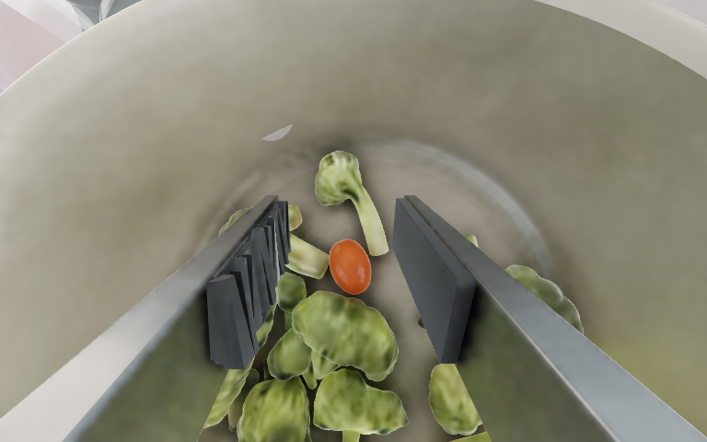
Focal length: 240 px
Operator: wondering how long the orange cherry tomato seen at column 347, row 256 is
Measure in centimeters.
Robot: approx. 3.1 centimetres
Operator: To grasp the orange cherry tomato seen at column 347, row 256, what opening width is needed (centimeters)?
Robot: approx. 2.2 centimetres
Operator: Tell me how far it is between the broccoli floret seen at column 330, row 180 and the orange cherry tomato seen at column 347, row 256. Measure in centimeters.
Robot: approx. 4.2 centimetres
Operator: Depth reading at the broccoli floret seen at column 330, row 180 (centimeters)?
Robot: approx. 13.4 centimetres
